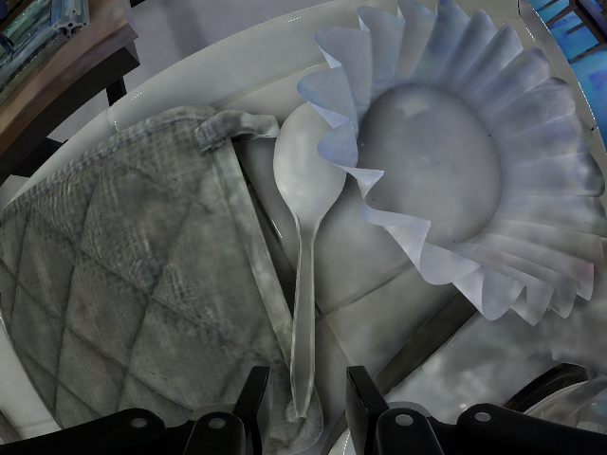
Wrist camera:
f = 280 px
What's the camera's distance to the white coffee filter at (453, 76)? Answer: 11.4 centimeters
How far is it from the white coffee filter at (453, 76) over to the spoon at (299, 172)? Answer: 9.7 centimeters
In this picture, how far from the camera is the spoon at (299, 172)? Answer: 11.0 centimeters
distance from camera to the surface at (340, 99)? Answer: 8.0 centimeters
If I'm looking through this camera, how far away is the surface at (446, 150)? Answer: 12.5 centimeters
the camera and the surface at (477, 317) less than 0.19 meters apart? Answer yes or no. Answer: yes
